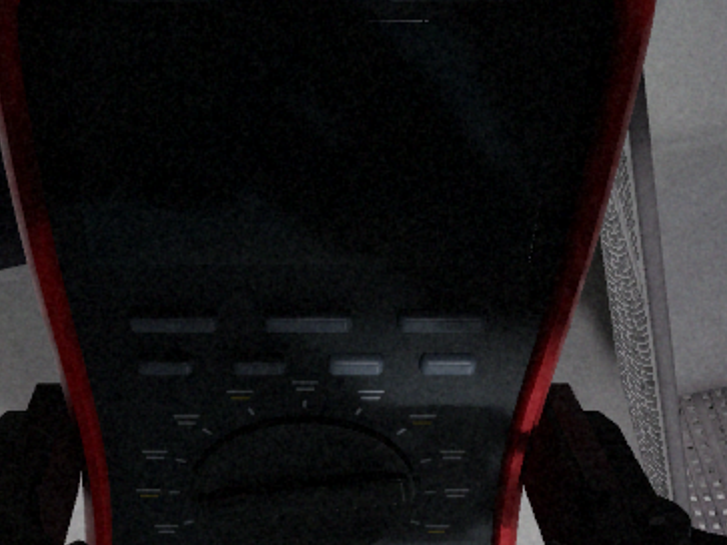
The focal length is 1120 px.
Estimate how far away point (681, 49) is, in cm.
36.9
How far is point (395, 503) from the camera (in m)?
0.20
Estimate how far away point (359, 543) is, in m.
0.21
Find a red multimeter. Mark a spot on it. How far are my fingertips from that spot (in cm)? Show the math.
Where the fingertips would meet: at (300, 414), depth ≈ 21.3 cm
Red multimeter: at (381, 295), depth ≈ 17.3 cm
Ahead = object depth - fingertip depth = 17.3 - 21.3 = -4.0 cm
Right of the fingertips ≈ 1.1 cm
Down from the fingertips ≈ -2.8 cm
Straight-line distance = √(ahead² + right² + down²) = √((-4.0)² + 1.1² + (-2.8)²) = 5.0 cm
